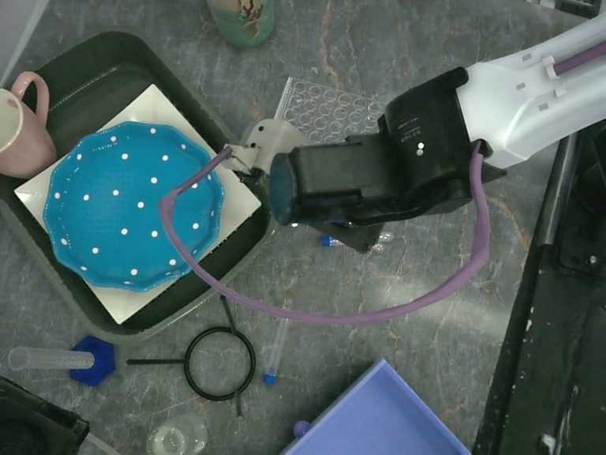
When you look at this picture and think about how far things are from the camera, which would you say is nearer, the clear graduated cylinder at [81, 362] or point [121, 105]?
The clear graduated cylinder at [81, 362].
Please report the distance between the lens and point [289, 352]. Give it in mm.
Approximately 664mm.
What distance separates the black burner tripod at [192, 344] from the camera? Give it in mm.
Approximately 663mm.
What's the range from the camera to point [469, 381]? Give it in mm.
Approximately 649mm.
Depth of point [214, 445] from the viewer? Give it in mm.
Approximately 643mm.
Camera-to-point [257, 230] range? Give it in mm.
Approximately 698mm.
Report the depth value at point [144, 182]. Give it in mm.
Approximately 667mm.
